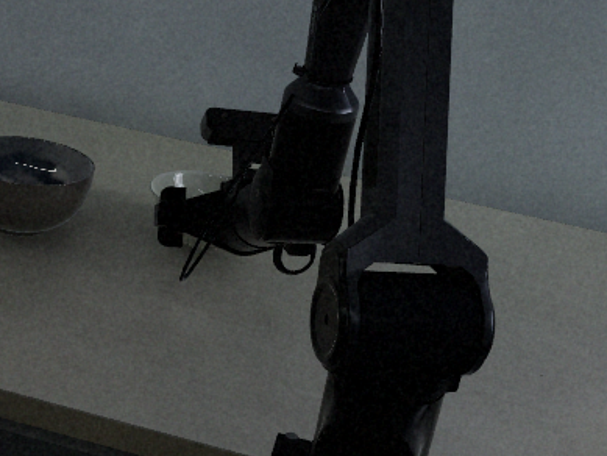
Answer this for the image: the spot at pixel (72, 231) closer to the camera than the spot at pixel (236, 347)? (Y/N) N
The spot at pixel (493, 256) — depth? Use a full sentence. From the viewpoint of this photo, the spot at pixel (493, 256) is 127.5 centimeters away.
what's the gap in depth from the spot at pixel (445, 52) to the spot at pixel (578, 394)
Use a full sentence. The depth of the spot at pixel (578, 394) exceeds that of the spot at pixel (445, 52) by 33.9 centimeters.
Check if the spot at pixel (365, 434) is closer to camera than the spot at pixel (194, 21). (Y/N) Y
